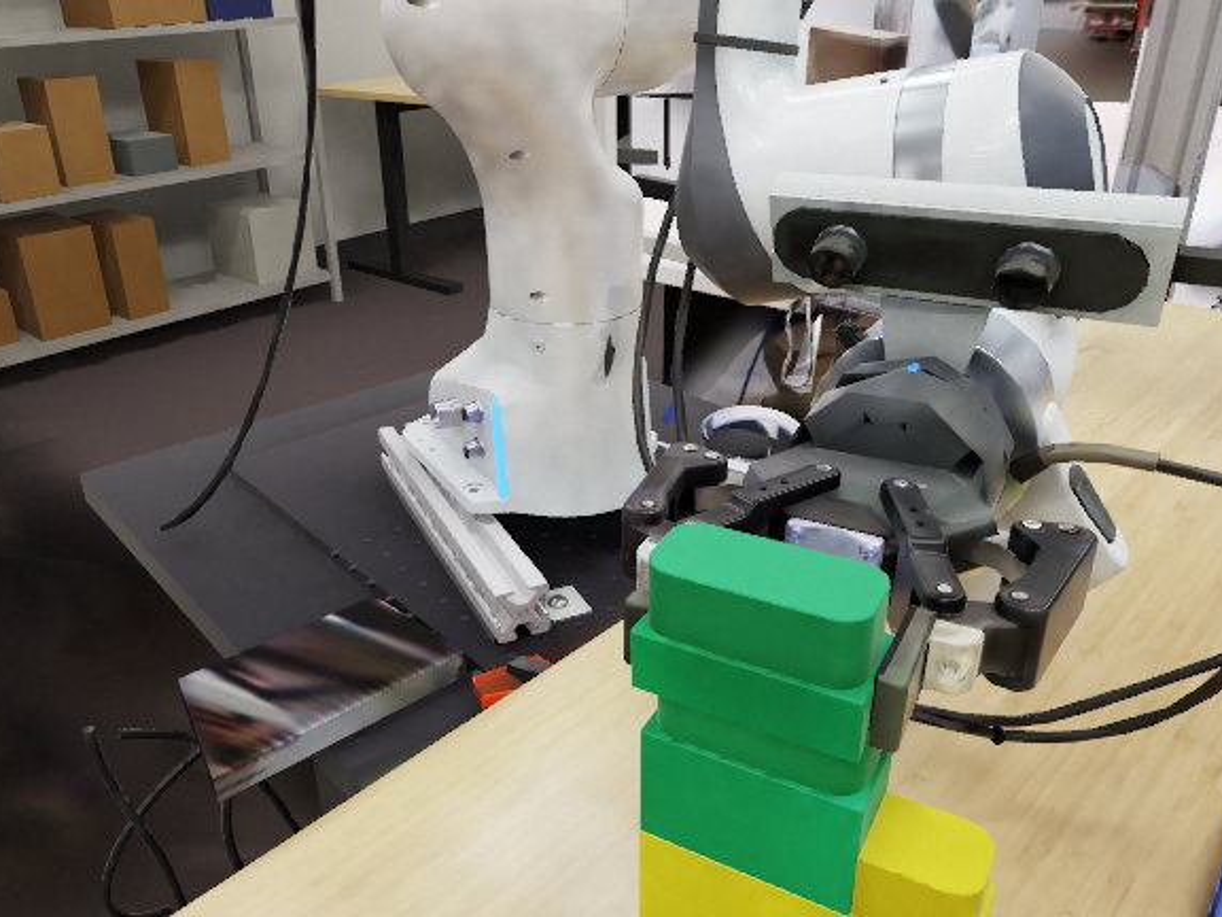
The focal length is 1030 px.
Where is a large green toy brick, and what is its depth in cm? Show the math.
Location: (771, 809)
Edge pixels: (640, 756), (871, 825)
Size in pixels = sqrt((871 - 640)^2 + (825 - 756)^2) = 241 px
Physical size ≈ 6.4 cm
Depth = focal length * physical size / size in pixels = 1030 * 6.4 / 241 = 27.4 cm
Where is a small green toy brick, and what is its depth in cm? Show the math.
Location: (809, 688)
Edge pixels: (649, 606), (878, 667)
Size in pixels = sqrt((878 - 649)^2 + (667 - 606)^2) = 237 px
Physical size ≈ 5.9 cm
Depth = focal length * physical size / size in pixels = 1030 * 5.9 / 237 = 25.6 cm
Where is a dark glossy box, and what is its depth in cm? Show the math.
Location: (223, 705)
Edge pixels: (197, 741), (424, 627)
Size in pixels = sqrt((424 - 197)^2 + (741 - 627)^2) = 254 px
Physical size ≈ 16.5 cm
Depth = focal length * physical size / size in pixels = 1030 * 16.5 / 254 = 66.9 cm
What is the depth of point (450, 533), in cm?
75.2
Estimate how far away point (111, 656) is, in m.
1.920
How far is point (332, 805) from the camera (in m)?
0.966
